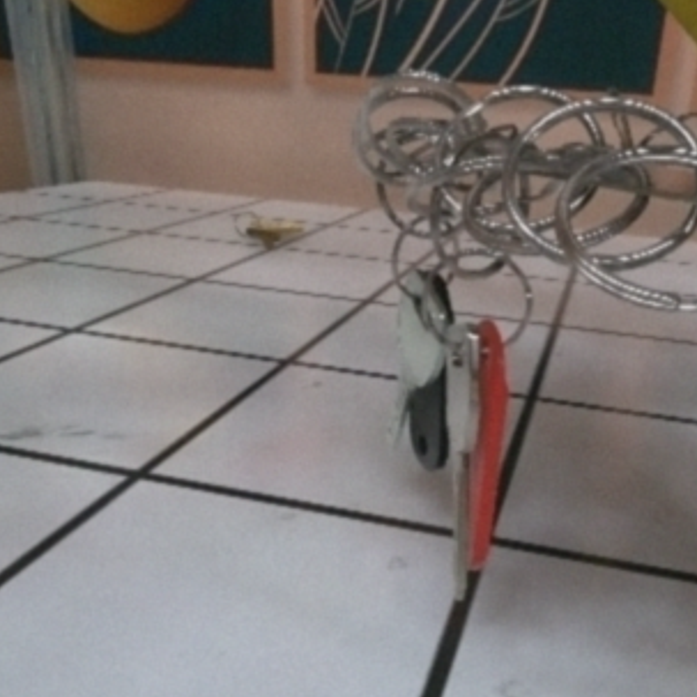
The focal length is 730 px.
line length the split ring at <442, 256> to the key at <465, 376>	0.022m.
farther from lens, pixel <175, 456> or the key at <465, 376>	Pixel <175, 456>.
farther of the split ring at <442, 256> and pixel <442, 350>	Pixel <442, 350>.
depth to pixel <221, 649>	0.146m.
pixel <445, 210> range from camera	0.119m.
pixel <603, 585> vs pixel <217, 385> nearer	Pixel <603, 585>.
